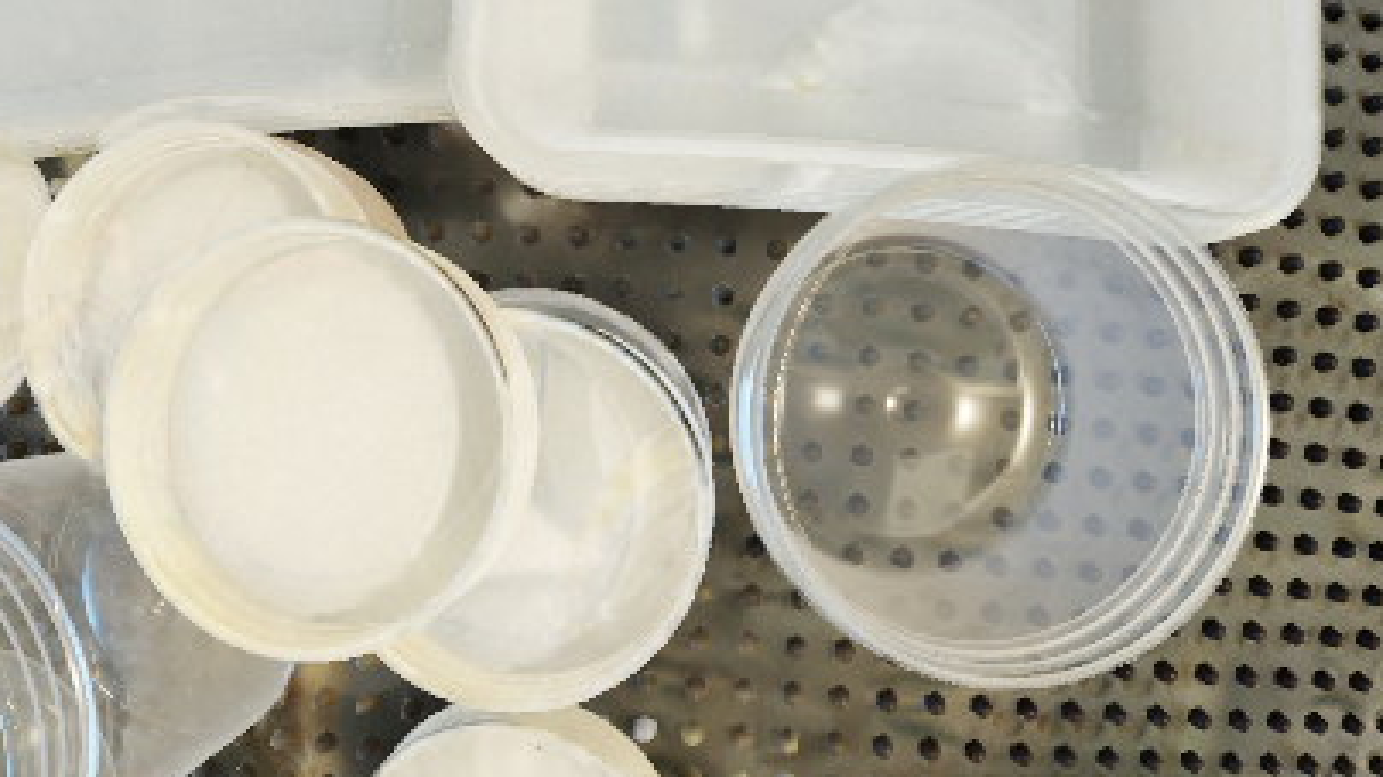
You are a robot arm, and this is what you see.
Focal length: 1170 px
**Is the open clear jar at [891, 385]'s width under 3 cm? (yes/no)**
no

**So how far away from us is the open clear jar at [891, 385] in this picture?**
20.5 cm

